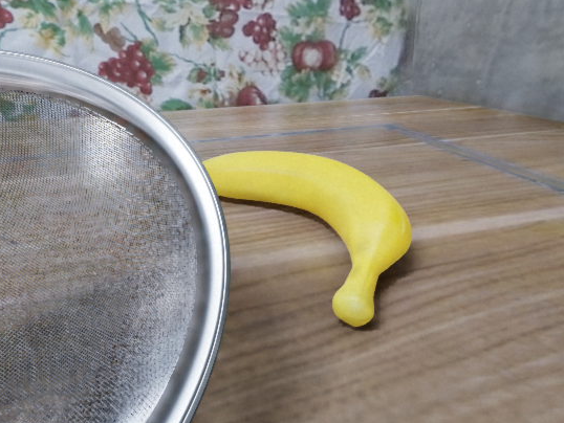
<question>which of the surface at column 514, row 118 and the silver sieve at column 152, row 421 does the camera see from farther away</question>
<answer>surface at column 514, row 118</answer>
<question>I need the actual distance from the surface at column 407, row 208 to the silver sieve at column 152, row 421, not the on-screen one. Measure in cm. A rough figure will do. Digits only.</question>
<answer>20</answer>
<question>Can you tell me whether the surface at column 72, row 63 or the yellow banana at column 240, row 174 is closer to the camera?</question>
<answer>yellow banana at column 240, row 174</answer>
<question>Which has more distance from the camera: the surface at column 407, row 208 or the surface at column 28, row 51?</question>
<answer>surface at column 28, row 51</answer>
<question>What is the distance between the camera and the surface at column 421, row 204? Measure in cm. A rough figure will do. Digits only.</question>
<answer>23</answer>
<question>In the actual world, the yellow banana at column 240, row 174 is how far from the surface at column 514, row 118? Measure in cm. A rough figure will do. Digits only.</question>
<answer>46</answer>
